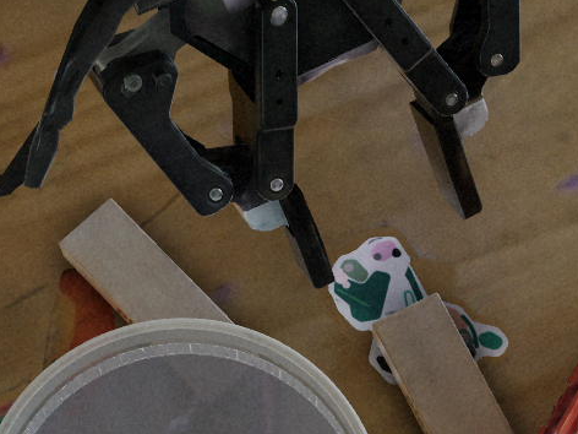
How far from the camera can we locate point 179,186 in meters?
0.784

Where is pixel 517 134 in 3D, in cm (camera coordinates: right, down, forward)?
(8.1, -2.9, 91.4)

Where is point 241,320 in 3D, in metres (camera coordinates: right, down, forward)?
(-0.016, 0.036, 0.894)

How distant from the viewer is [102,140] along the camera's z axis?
919 mm

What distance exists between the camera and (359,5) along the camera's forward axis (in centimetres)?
77.1

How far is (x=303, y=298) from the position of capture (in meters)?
0.896

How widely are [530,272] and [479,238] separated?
0.071ft

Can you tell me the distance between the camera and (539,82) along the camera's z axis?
920mm

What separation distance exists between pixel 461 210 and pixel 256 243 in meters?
0.103

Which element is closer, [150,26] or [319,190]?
[150,26]

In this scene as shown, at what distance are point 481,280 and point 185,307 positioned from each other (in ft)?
0.341

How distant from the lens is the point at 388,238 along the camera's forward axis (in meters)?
0.902

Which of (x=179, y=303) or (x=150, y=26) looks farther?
(x=179, y=303)

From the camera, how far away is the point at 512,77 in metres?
0.921

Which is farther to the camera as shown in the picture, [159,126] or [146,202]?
[146,202]

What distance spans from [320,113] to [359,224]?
1.75 inches

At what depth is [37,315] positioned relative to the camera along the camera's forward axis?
2.946ft

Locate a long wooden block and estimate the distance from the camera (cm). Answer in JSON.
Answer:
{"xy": [114, 272], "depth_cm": 88.7}
